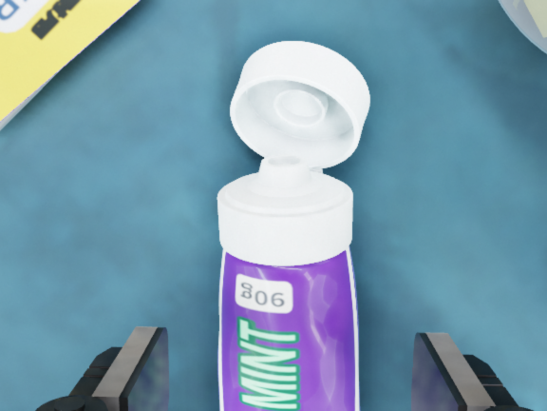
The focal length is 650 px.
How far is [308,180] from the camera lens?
15.2cm

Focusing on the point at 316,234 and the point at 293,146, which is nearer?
the point at 316,234

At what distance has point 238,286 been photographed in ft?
0.502

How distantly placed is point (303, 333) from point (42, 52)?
9.8 centimetres

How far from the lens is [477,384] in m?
0.122

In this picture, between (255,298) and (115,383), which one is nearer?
(115,383)

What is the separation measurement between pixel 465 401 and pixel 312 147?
0.079 metres

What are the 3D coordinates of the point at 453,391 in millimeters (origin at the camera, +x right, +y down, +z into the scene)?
(33, 34, 120)

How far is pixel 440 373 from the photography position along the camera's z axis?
12.8 cm

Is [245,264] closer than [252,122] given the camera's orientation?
Yes

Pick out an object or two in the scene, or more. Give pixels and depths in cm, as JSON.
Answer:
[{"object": "toothpaste tube", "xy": [286, 254], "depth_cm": 14.4}]

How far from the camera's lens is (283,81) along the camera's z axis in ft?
0.525

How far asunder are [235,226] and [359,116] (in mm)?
39

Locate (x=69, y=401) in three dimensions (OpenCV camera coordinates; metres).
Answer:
(-0.034, 0.033, 0.109)

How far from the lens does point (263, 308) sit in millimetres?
151

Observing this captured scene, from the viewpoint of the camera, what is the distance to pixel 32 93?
0.171 m

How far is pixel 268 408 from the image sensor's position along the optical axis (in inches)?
6.40

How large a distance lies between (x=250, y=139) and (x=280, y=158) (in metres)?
0.015
